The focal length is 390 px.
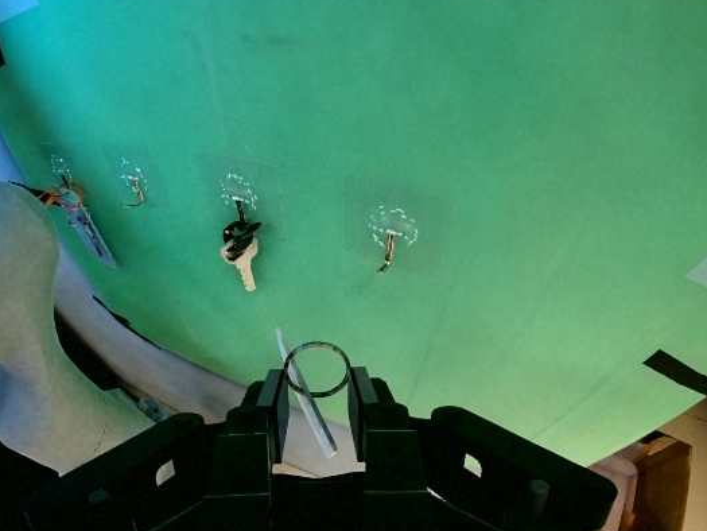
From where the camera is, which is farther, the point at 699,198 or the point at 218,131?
the point at 218,131

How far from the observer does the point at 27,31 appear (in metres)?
0.167

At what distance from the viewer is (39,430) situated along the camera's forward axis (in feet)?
0.759

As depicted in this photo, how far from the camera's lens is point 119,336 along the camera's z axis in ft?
1.994

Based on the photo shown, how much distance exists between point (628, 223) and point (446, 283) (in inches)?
4.19

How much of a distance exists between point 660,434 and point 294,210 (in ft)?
3.555

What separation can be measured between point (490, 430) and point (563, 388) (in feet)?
0.645

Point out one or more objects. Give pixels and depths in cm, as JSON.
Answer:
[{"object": "white card", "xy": [317, 415], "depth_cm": 13.5}, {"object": "silver key", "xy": [232, 251], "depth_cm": 24.8}]

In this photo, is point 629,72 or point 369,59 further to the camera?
point 369,59

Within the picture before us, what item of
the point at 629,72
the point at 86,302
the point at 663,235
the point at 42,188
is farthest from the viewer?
the point at 86,302

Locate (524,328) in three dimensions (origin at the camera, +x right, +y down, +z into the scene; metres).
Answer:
(0.104, 0.036, 0.221)

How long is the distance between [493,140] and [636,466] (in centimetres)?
127.4

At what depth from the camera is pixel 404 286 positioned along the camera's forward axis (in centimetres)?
23.5

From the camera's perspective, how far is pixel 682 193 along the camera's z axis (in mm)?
124

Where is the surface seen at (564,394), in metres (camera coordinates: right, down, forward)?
(0.158, 0.090, 0.251)

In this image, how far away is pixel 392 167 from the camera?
0.178m

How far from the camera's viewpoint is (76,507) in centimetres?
5.6

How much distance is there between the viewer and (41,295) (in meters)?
0.226
